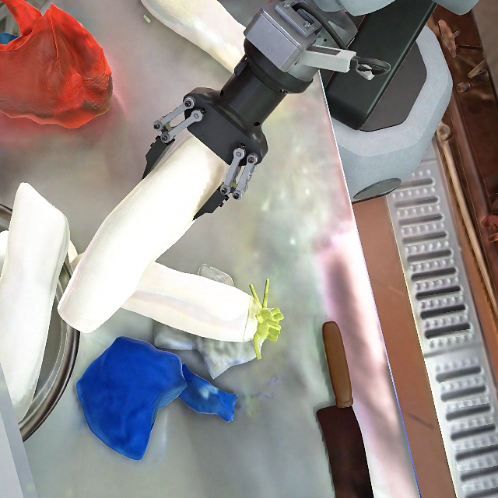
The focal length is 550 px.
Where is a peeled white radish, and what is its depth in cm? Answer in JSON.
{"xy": [191, 163], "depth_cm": 54.4}
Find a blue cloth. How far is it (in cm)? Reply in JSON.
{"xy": [127, 421], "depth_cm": 69.0}
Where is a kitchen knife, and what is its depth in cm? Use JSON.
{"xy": [346, 480], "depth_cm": 71.8}
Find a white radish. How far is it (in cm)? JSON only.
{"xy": [201, 309], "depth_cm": 65.7}
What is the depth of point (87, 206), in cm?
74.9
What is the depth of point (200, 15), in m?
0.749
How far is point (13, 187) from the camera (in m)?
0.741
